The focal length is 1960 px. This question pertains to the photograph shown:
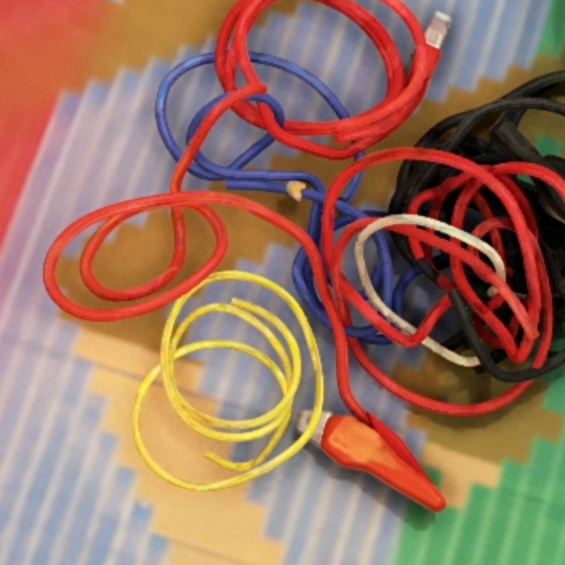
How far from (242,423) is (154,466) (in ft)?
0.119

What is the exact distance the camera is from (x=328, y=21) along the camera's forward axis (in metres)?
0.751

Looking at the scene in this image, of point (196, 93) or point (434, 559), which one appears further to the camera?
point (196, 93)

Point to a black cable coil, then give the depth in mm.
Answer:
[468,120], 704 mm

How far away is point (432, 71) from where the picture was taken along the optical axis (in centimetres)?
72.6

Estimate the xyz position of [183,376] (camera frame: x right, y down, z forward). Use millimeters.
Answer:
(-36, 34, 702)

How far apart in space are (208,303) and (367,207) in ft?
0.230

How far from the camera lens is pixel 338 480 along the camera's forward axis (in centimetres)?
69.4

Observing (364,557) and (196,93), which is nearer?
(364,557)

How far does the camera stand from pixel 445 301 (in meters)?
0.685

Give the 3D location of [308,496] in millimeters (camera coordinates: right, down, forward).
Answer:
(9, 75, 691)

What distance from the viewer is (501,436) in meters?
0.703

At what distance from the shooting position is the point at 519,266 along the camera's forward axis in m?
0.699

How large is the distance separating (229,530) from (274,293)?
0.291 feet

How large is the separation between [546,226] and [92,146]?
17.0 centimetres

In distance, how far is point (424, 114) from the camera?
741 mm

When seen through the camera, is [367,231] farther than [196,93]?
No

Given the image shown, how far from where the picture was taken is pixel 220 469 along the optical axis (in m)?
0.692
